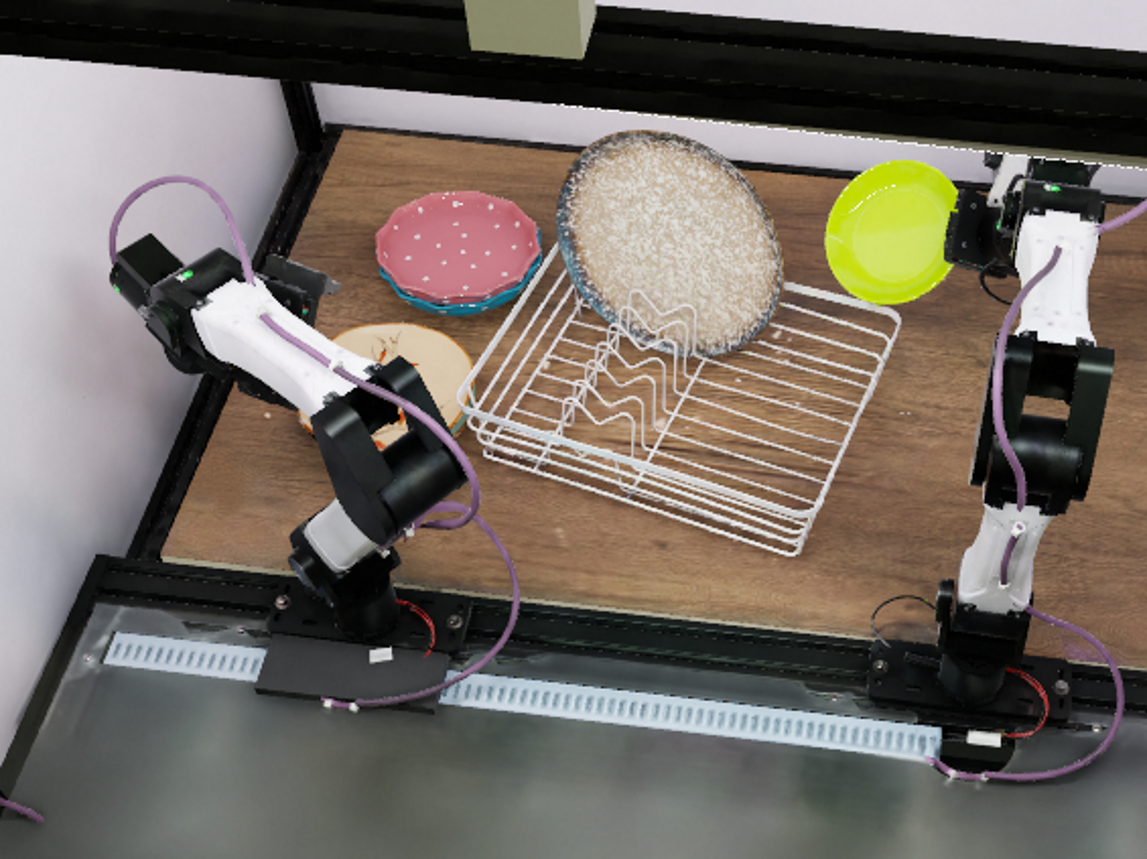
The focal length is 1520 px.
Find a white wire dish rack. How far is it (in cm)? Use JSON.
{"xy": [591, 449], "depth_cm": 155.0}
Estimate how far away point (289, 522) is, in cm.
163.5
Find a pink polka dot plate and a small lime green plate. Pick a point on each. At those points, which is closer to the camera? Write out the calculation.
Pink polka dot plate: at (415, 252), depth: about 183.9 cm
Small lime green plate: at (912, 200), depth: about 158.7 cm
Depths: 158.7 < 183.9
Closer: small lime green plate
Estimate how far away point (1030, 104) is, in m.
0.601
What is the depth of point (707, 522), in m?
1.642
